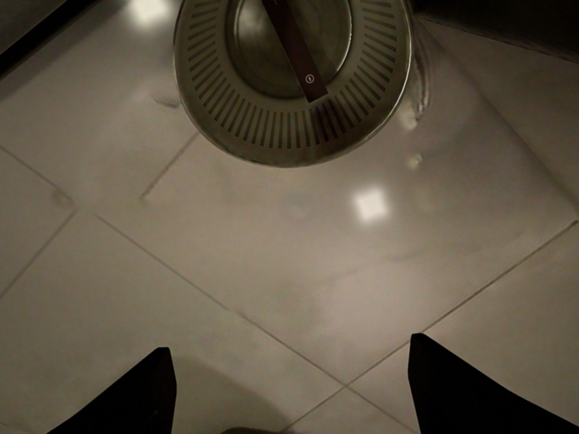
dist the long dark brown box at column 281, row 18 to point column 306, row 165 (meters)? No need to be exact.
I get 0.28m.
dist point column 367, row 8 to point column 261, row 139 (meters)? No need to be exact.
I get 0.20m.
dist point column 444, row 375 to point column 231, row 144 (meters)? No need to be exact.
I get 0.37m.
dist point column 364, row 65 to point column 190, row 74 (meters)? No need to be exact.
I get 0.22m.
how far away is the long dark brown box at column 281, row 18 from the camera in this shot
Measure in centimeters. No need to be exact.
58cm, roughly.
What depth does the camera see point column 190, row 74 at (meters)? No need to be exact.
Maybe 0.42m.
